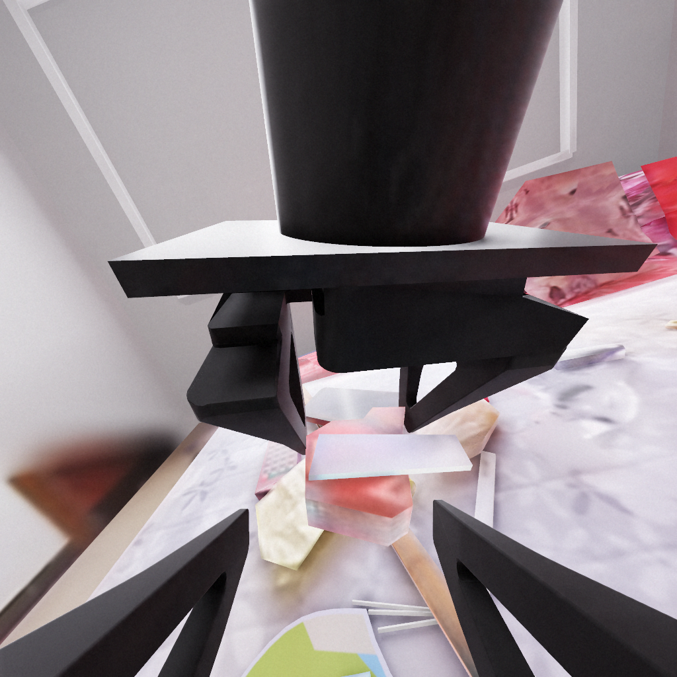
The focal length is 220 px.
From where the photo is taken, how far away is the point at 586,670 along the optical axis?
0.029m

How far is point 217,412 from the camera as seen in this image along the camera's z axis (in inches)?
1.88

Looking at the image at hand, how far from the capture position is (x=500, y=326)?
5.5 cm

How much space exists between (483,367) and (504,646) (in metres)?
0.062

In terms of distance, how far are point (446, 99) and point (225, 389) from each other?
6.5 centimetres

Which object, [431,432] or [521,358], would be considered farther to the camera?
[431,432]

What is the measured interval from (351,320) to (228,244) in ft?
0.095

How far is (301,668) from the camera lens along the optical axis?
129mm

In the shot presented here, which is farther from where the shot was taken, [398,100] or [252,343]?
[252,343]

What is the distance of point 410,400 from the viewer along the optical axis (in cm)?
12.0

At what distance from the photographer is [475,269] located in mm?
42

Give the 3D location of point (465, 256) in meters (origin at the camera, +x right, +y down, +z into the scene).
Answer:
(0.024, -0.015, 0.040)

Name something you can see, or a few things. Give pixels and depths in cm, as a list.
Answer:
- small grey block [567, 360]: 27.1 cm

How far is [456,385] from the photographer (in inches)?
3.15

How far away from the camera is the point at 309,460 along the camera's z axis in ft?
0.301

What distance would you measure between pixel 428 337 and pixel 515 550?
0.148ft

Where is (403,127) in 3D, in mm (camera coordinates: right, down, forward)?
(10, -32, 33)

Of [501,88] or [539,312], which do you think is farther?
[539,312]
